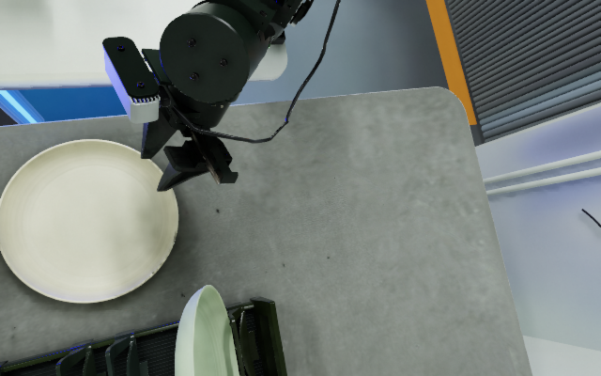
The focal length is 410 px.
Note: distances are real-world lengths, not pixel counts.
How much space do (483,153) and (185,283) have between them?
1.37m

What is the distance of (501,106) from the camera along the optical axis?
1.60 meters

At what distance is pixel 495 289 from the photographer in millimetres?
710

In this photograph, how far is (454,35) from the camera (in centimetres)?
179.2

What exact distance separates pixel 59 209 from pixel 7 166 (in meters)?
0.08

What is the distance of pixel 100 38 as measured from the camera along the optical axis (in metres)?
0.55

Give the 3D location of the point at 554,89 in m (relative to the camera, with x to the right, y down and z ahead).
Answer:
(0.880, -0.340, 1.405)

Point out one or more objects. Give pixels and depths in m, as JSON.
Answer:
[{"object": "cream plate", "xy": [71, 220], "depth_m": 0.502}]

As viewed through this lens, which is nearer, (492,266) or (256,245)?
(256,245)

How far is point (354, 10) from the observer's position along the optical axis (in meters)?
1.63

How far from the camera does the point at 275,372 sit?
1.719 feet

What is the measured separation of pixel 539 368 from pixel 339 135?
1.10 metres

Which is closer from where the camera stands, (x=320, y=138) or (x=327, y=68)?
(x=320, y=138)

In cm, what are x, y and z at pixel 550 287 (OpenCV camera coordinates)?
(86.4, 34.2, 140.0)

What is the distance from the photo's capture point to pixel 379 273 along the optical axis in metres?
0.64

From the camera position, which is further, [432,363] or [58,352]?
[432,363]

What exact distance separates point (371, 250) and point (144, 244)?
0.34 meters

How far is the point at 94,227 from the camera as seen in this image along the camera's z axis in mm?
510
